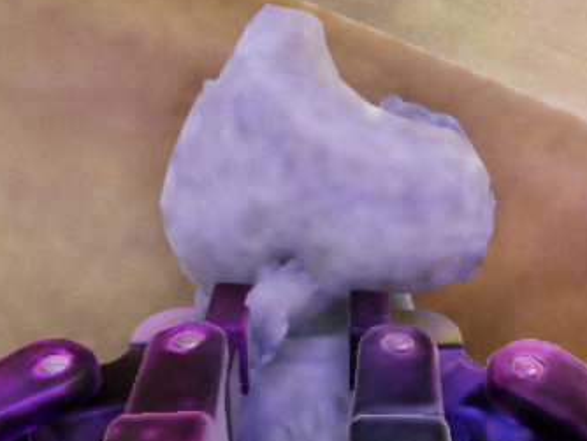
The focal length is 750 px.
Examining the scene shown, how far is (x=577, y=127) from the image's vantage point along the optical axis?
0.20 metres

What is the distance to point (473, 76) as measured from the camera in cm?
20.1

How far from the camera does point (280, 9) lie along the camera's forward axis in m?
0.13

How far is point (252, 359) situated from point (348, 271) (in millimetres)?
23

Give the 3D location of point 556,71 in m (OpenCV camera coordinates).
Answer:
(0.227, -0.129, 0.630)

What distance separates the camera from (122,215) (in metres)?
0.18

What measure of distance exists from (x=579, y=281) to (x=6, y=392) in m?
0.15

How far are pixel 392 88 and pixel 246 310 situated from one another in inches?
3.29

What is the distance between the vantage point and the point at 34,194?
18.0cm

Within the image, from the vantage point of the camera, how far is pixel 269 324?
127 mm

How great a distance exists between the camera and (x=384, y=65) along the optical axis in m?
0.19

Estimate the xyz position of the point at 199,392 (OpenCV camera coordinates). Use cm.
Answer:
(-1.2, 2.3, 10.3)

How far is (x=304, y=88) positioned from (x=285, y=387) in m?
0.05

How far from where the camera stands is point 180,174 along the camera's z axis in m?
0.13

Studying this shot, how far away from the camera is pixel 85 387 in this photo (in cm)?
10.9

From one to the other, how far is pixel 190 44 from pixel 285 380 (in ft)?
0.29

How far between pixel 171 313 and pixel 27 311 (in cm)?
6.7

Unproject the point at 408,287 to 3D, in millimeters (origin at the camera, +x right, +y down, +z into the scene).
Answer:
(19, 11, 124)
